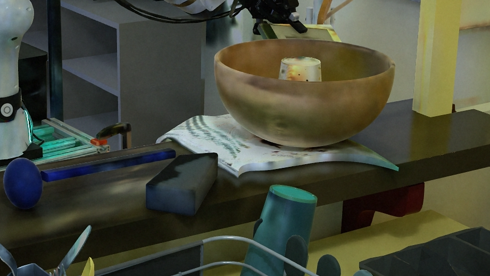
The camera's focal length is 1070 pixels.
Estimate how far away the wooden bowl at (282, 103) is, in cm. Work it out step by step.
Real size ≈ 25.5 cm
Edge pixels: (217, 89), (389, 96)
Apparent size = √((389 - 217)² + (96 - 89)²) = 172 px
Depth = focal length · real size / apparent size = 1070 · 25.5 / 172 = 158.6 cm
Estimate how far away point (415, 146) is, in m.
1.675
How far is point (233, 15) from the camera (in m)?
2.109
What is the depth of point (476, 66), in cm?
192.4
